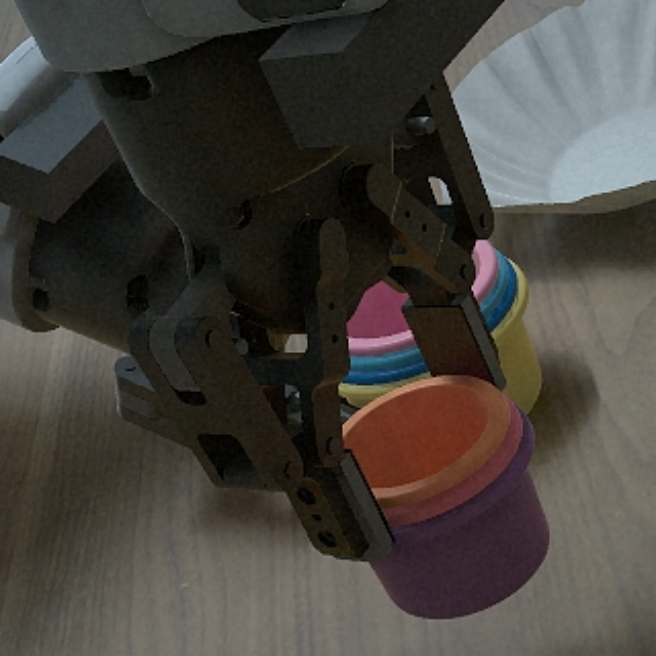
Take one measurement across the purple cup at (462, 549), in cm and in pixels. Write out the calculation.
True span ≈ 5.6 cm
Edge pixels: (403, 610), (532, 479)
Apparent span = √((532 - 403)² + (610 - 479)²) = 184 px
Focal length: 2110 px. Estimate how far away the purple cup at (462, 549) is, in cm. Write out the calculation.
Depth = focal length × true span / apparent span = 2110 × 5.6 / 184 = 64.2 cm
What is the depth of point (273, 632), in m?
0.749
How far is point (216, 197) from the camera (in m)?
0.551
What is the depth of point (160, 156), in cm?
55.0
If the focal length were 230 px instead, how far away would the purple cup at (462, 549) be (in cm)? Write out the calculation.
Depth = focal length × true span / apparent span = 230 × 5.6 / 184 = 7.0 cm
